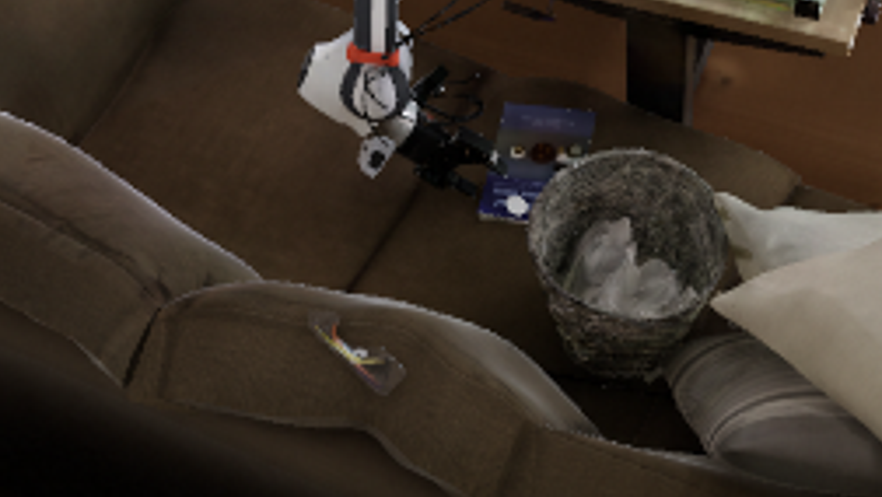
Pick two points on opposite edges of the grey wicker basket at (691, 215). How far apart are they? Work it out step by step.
Physical size ≈ 29.9 cm
Opposite edges: (598, 154), (664, 353)
Apparent size = sqrt((664 - 598)^2 + (353 - 154)^2) = 210 px
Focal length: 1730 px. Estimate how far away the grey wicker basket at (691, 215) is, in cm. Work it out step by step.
Distance from the camera = focal length * physical size / apparent size = 1730 * 29.9 / 210 = 246.3 cm
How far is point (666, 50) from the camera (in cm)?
273.7
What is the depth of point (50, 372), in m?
2.375
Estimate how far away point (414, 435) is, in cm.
213.4
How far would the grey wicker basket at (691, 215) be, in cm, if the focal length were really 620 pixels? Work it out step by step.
Distance from the camera = focal length * physical size / apparent size = 620 * 29.9 / 210 = 88.3 cm
